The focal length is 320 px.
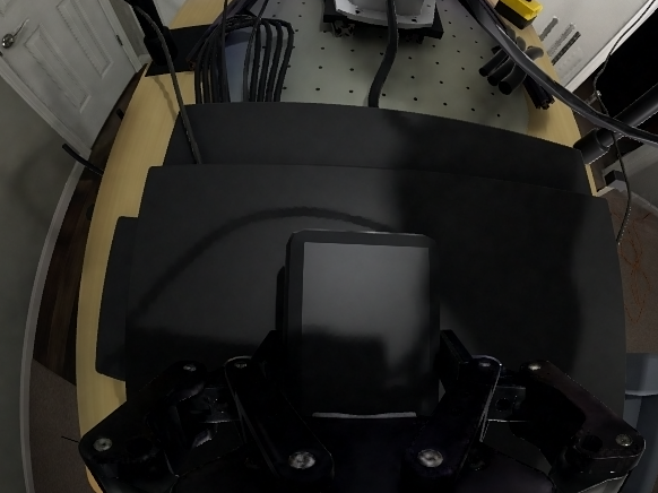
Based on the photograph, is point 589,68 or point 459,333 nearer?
point 459,333

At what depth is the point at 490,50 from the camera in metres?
0.397

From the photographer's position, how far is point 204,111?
0.816ft

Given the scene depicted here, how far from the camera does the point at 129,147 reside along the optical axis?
0.330m

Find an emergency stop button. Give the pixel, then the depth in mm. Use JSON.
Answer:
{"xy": [519, 9], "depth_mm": 400}

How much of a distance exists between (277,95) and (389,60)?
12.8 centimetres

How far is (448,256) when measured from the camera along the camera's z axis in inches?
7.73

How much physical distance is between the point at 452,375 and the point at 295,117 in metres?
0.225

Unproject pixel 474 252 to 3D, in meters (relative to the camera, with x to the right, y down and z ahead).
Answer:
(0.098, 0.004, 0.198)

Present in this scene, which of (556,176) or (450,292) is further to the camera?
(556,176)

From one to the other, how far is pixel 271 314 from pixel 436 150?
0.186m

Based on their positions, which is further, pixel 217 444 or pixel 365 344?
pixel 217 444

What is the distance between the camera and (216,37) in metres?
0.329

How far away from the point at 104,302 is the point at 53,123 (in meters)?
1.647

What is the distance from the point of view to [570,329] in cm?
18.6

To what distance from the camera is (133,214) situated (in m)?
0.309

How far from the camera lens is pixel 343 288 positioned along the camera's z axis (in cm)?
13.1

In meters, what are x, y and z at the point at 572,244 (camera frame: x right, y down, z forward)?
(0.198, -0.002, 0.204)
